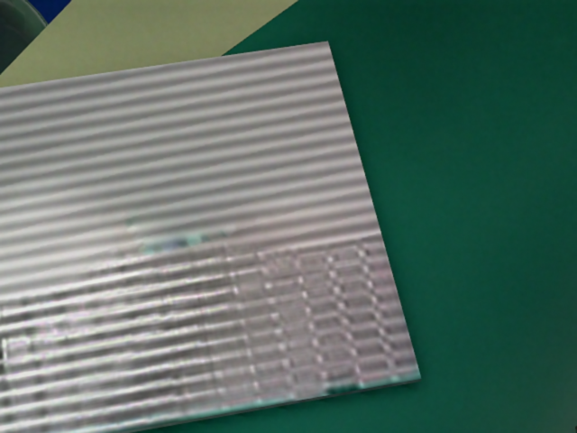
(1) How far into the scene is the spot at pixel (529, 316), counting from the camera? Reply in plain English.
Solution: That's 518 millimetres.
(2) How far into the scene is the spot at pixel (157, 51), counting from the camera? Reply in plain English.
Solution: That's 554 millimetres.
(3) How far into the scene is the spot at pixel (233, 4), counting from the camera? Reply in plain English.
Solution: That's 564 millimetres.
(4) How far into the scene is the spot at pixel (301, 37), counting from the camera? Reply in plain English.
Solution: That's 559 millimetres.
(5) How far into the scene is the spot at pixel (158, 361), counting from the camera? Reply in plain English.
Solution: That's 504 millimetres.
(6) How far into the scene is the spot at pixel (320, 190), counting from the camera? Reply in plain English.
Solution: That's 531 millimetres.
